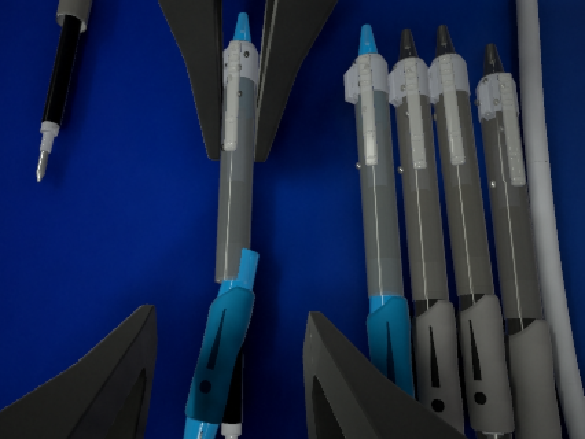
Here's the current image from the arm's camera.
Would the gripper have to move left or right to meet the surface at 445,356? Right
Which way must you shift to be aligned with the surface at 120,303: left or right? Left
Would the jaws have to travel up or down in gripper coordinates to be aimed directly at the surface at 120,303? Down
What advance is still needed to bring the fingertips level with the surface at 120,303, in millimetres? 21 mm
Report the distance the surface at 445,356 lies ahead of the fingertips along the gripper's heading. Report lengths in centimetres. 0.7 cm
